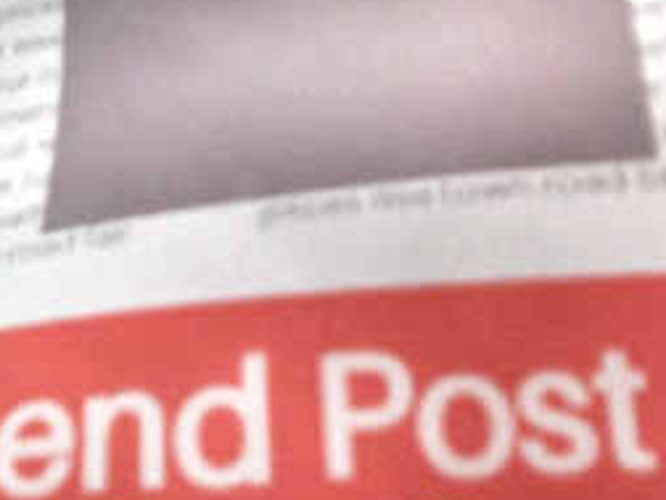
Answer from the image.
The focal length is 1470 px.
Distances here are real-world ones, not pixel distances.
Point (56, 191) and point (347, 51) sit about 4.9 cm from each other.
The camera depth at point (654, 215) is 19.9 cm.
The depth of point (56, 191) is 21.9 cm.
